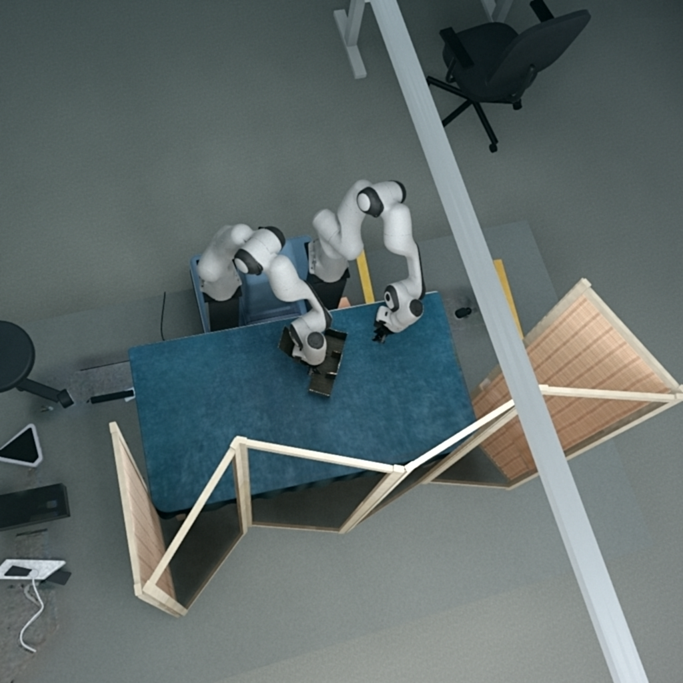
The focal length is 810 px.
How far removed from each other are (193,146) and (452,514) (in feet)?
8.280

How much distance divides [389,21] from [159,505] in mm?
2148

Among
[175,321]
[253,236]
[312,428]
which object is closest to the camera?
[253,236]

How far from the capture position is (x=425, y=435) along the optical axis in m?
3.497

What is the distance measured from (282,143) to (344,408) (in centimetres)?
195.4

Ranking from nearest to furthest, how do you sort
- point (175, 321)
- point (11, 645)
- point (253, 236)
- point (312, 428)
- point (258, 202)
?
1. point (253, 236)
2. point (312, 428)
3. point (11, 645)
4. point (175, 321)
5. point (258, 202)

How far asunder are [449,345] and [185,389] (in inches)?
46.89

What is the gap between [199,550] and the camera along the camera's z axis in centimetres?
390.9

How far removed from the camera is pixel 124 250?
438.8cm

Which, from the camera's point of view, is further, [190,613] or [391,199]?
[190,613]

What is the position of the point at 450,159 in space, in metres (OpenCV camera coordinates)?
(0.239, -0.399, 1.768)

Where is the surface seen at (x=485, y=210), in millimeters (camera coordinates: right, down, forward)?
(849, -774, 4760)

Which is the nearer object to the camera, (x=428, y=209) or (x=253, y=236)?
(x=253, y=236)

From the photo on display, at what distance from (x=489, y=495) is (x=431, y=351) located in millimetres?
999

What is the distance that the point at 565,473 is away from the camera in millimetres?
1558

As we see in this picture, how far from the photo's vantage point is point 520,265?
466.5 cm

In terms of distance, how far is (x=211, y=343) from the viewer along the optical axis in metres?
3.517

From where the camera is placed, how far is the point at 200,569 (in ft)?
12.731

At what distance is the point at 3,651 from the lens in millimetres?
3655

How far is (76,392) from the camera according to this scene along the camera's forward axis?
161.17 inches

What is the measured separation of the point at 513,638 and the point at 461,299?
5.920 ft

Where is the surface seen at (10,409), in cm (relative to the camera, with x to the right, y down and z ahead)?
(-165.3, 34.1, 402.3)

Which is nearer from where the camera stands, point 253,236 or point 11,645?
point 253,236
